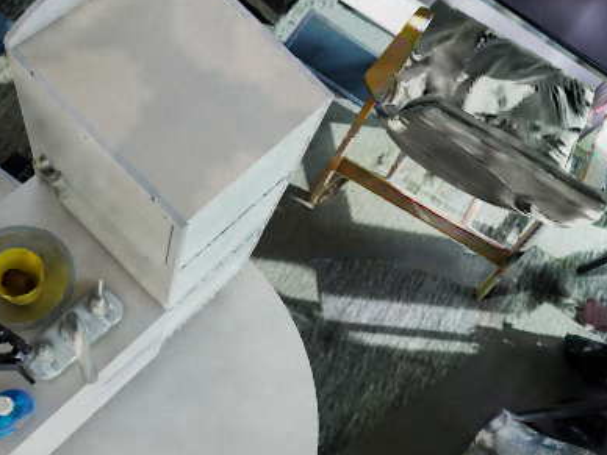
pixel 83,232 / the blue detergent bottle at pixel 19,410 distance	30 centimeters
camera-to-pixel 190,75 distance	88 centimeters
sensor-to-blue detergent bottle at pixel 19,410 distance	98 centimeters
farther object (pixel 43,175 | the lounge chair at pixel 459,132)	The lounge chair at pixel 459,132
